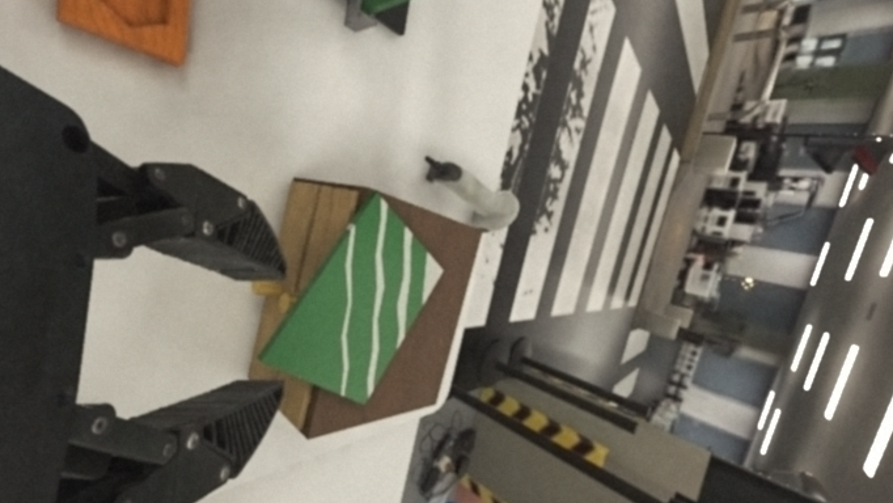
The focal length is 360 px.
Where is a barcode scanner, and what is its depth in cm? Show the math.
Pixel: (472, 189)
Endpoints: (427, 175), (513, 221)
Apparent span = sqrt((513 - 427)^2 + (221 - 175)^2) = 98 px
True span: about 14.5 cm
Distance = focal length * true span / apparent span = 360 * 14.5 / 98 = 53.3 cm
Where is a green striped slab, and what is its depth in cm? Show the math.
Pixel: (379, 283)
Endpoints: (309, 382), (412, 234)
Apparent span = sqrt((412 - 309)^2 + (382 - 234)^2) = 180 px
True span: about 14.9 cm
Distance = focal length * true span / apparent span = 360 * 14.9 / 180 = 29.8 cm
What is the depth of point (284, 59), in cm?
33.1
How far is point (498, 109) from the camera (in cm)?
58.3
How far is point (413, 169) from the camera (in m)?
0.48
